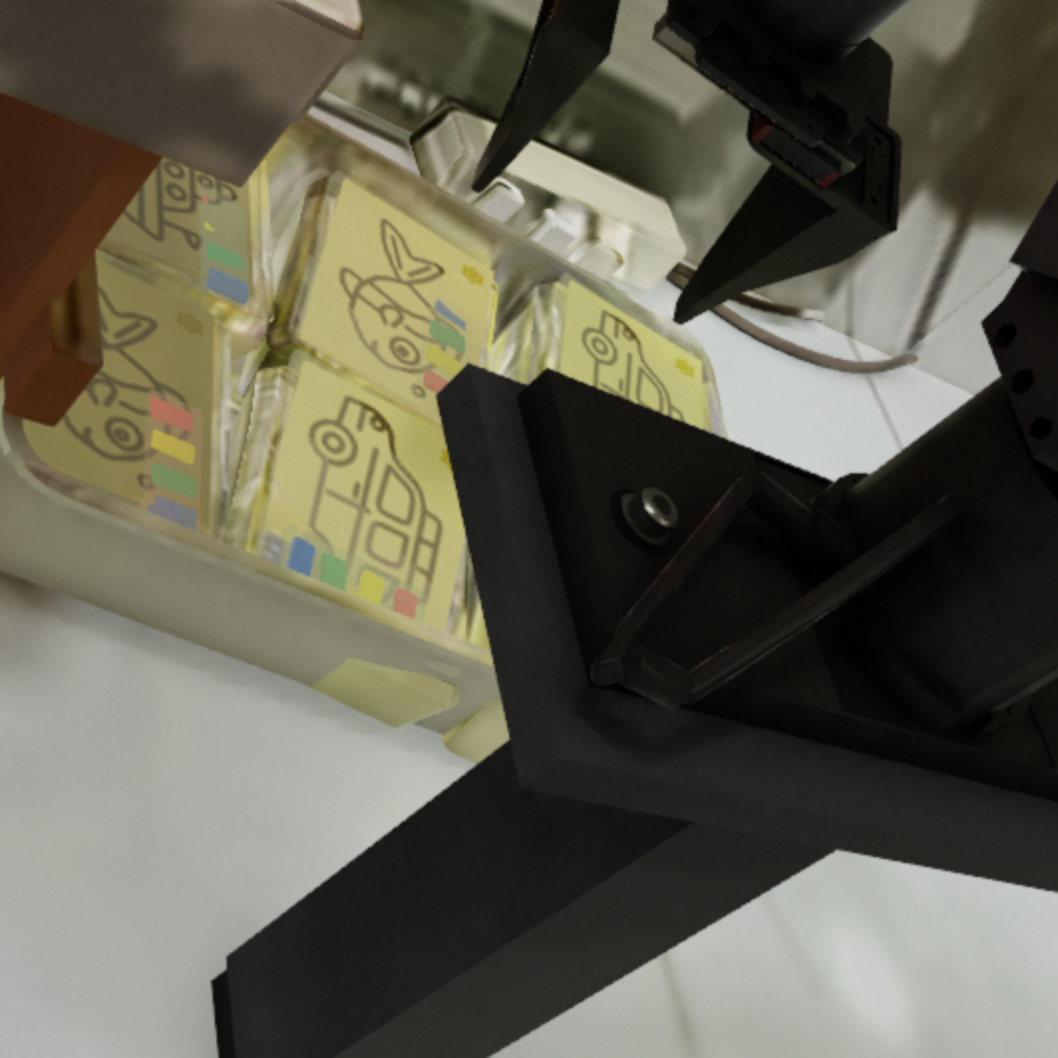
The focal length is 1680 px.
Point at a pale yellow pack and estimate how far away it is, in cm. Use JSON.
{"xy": [366, 311], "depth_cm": 72.6}
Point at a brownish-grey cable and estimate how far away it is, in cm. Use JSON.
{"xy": [907, 360], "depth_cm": 120.9}
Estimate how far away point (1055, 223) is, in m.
0.339
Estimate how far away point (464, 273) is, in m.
0.793
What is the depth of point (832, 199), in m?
0.546
